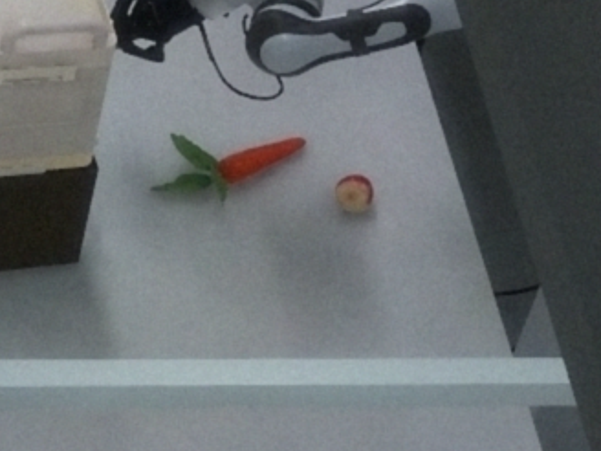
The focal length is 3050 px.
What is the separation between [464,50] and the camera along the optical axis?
6.10 meters

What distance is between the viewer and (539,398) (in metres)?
2.84

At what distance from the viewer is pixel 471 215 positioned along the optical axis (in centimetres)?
580.1

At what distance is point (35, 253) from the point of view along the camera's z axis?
4.46 metres

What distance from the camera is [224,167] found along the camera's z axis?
4644mm

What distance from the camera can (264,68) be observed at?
432.5 cm

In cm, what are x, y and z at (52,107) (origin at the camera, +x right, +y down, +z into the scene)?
(-34.5, -16.4, 423.2)

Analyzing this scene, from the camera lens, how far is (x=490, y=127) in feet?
19.58

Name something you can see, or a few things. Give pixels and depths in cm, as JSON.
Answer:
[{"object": "cream container", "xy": [10, 19], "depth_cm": 420.4}, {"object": "carrot", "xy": [233, 171], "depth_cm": 464.3}]

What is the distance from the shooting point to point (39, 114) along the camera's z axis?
166.80 inches
